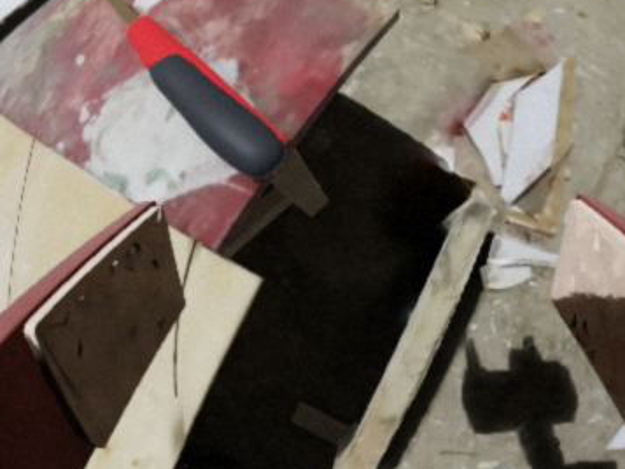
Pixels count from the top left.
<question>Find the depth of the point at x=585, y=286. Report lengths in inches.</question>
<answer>about 2.3 in</answer>
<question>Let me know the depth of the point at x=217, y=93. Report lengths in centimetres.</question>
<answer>about 20.1 cm</answer>
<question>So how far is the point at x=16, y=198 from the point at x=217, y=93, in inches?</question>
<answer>about 6.7 in</answer>
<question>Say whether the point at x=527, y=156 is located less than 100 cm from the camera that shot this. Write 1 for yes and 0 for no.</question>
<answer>1</answer>
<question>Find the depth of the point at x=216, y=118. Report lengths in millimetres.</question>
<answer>about 198 mm</answer>
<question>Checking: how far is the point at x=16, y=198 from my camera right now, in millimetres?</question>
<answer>about 236 mm</answer>
